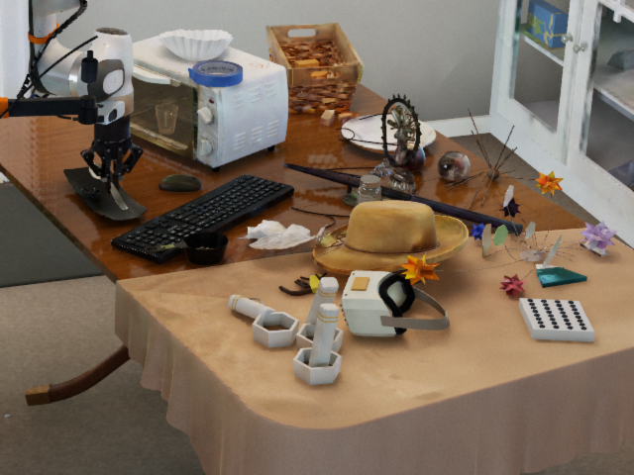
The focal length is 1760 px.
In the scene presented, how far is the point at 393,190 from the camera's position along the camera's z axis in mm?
3780

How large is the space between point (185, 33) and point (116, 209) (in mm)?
554

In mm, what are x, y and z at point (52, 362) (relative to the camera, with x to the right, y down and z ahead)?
(-700, 332, 4656)

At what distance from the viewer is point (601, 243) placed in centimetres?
358.4

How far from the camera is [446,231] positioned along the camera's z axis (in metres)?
3.560

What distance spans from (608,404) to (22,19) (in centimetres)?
282.6

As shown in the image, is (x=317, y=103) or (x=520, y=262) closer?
(x=520, y=262)

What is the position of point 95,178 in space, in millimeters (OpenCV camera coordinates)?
(-473, -126, 3755)

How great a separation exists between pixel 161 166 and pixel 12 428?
861 millimetres

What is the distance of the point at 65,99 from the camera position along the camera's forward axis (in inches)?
111.06

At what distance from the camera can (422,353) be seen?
3.206 meters

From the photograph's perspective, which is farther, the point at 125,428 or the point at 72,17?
the point at 125,428

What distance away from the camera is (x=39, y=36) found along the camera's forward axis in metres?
3.471

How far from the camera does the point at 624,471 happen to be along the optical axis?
4290 mm

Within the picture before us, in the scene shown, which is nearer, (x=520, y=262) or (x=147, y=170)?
(x=520, y=262)

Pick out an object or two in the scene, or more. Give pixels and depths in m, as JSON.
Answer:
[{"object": "dark teal slab", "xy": [559, 275], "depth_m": 3.495}, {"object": "white vr headset", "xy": [361, 303], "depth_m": 3.210}, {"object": "small white block", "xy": [566, 316], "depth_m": 3.308}, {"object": "blue tape roll", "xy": [200, 72], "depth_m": 3.834}]

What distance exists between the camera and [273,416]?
9.807 ft

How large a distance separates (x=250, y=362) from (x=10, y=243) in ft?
7.465
